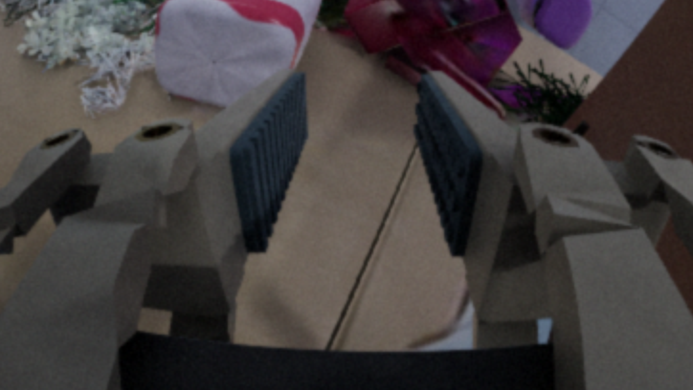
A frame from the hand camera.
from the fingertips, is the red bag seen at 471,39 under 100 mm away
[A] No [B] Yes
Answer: [A]
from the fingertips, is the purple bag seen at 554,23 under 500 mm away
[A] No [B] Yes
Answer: [B]
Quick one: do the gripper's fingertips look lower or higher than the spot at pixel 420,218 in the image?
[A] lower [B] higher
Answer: [B]
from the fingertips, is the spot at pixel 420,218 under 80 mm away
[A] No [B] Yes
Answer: [A]
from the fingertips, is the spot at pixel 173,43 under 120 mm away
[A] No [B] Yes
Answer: [A]
